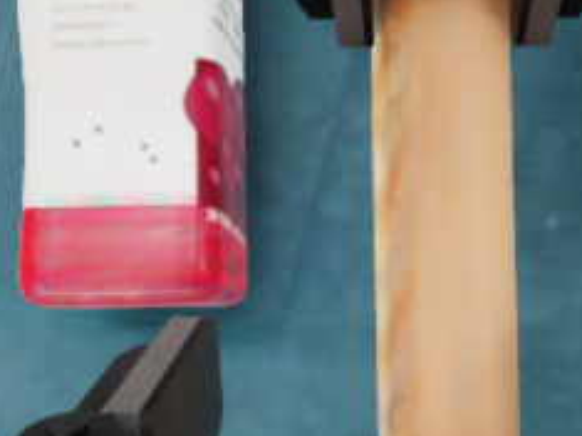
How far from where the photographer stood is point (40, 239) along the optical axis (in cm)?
26.7

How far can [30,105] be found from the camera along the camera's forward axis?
0.273 metres

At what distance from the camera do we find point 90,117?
26.8 cm

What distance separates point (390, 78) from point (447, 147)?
17 mm

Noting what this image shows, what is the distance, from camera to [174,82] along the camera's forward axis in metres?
0.267

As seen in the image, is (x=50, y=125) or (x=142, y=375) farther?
(x=50, y=125)

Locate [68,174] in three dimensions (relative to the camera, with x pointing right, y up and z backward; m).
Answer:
(-0.062, 0.012, -0.267)

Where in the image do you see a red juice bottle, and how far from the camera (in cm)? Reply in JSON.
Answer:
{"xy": [137, 110], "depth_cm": 26.7}

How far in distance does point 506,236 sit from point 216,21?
0.145 metres

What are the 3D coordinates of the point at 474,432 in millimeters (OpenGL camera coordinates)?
(31, -36, -149)

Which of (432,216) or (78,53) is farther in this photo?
(78,53)

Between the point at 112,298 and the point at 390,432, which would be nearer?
the point at 390,432

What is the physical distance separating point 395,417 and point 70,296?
13.6cm

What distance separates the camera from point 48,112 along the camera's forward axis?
270 millimetres

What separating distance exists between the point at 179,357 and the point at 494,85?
7.2cm

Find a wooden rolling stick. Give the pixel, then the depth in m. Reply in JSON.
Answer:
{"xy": [437, 385], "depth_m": 0.150}

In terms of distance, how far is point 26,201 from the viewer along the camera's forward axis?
271mm

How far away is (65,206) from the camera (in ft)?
0.874

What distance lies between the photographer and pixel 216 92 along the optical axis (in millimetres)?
271
